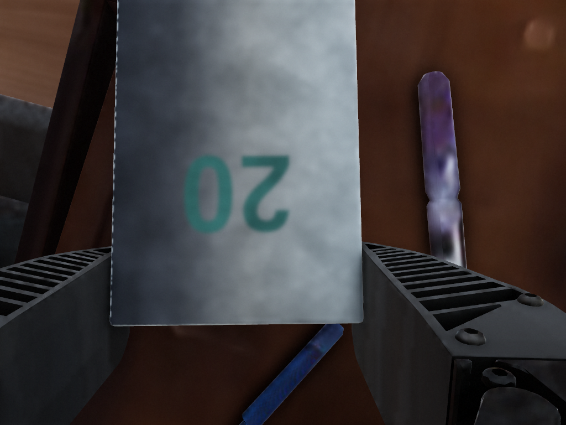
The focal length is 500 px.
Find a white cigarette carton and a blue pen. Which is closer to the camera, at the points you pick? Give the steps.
White cigarette carton: at (212, 245), depth ≈ 11.1 cm
Blue pen: at (326, 334), depth ≈ 20.2 cm
Depths: 11.1 < 20.2
Closer to the camera: white cigarette carton
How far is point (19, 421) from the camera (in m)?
0.08
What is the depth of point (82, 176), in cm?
21.6
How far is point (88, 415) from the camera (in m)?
0.21
